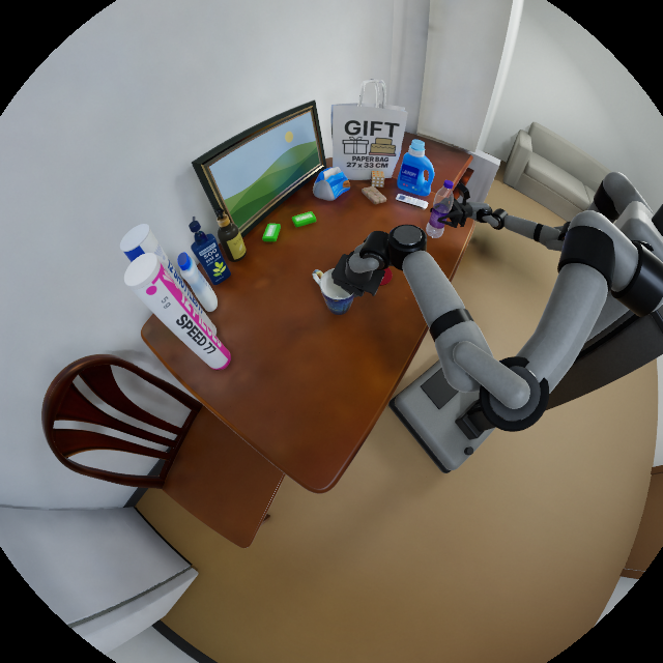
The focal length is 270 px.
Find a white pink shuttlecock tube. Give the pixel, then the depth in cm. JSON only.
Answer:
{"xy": [201, 343], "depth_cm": 54.4}

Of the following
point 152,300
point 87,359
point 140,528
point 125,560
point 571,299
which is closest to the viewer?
point 571,299

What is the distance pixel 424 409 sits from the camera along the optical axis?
1186mm

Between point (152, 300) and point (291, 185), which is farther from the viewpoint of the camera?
point (291, 185)

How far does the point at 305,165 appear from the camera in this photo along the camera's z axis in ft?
3.241

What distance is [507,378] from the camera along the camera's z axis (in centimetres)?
24.6

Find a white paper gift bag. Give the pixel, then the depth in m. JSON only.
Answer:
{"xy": [367, 145], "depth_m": 0.919}

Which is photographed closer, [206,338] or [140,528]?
[206,338]

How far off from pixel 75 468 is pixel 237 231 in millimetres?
885

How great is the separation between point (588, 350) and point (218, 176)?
111.0 centimetres

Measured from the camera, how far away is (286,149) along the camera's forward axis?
86.0 centimetres

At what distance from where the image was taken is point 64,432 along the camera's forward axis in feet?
1.458

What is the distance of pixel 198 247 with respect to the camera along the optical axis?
2.165 feet

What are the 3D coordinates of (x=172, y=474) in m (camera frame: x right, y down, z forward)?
(-0.621, 0.561, 0.835)

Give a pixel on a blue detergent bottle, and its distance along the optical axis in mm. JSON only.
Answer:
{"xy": [410, 159], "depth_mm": 885}

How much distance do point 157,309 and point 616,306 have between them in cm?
83.2

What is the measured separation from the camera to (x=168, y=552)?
2.987 feet

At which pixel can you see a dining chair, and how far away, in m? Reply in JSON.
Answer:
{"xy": [220, 478], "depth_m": 0.843}

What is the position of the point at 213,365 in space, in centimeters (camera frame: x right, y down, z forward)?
(-29.8, 8.5, 64.3)

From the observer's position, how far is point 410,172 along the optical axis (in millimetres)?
936

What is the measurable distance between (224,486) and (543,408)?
99.0cm
